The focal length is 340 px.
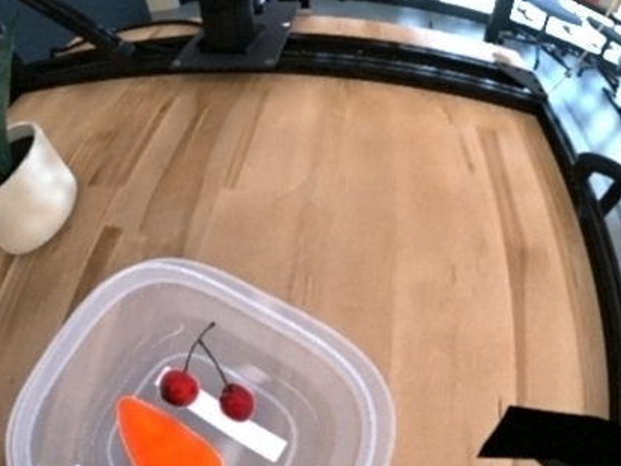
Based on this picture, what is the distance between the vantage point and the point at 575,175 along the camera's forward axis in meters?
0.259

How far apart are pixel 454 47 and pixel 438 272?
14.45 inches

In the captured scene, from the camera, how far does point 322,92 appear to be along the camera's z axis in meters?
0.332

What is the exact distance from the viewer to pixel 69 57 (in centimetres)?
38.6

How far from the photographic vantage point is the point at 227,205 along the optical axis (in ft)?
0.825

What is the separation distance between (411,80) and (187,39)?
0.280m

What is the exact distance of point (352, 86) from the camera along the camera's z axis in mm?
340

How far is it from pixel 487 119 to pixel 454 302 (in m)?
0.220

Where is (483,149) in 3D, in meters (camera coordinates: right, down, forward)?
(0.166, -0.079, 0.294)

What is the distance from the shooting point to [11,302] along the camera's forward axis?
0.198 meters

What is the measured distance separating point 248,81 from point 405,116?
16.8cm

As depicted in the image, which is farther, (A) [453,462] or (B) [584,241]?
(B) [584,241]

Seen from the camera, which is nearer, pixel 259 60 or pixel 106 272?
pixel 106 272

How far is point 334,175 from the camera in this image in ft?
0.884

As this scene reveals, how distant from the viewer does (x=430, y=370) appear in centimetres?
18.8

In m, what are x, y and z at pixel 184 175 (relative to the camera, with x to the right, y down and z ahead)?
(-0.104, -0.049, 0.268)

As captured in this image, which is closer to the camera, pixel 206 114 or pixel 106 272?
pixel 106 272
